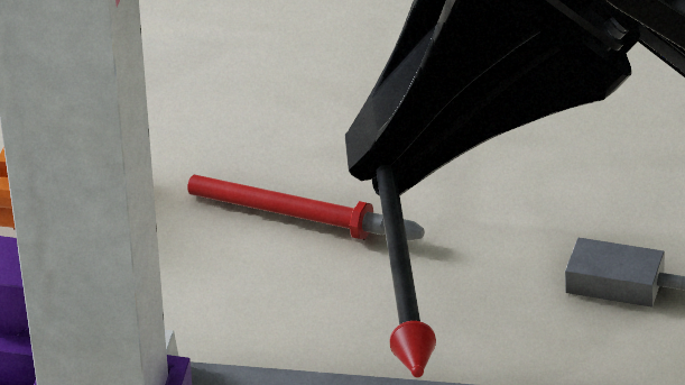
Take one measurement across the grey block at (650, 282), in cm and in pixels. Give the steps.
Physical size ~ 1.7 cm
Edge pixels: (646, 306), (656, 249)
Apparent size = sqrt((656 - 646)**2 + (306 - 249)**2) = 58 px
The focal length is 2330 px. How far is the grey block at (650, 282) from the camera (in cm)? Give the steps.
Distance from the camera = focal length * physical size / apparent size = 2330 * 1.7 / 58 = 68.3 cm
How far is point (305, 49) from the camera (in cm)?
76.7
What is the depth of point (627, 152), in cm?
71.6
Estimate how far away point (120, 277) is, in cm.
50.9
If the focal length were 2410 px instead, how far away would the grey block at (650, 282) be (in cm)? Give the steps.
Distance from the camera = focal length * physical size / apparent size = 2410 * 1.7 / 58 = 70.6 cm
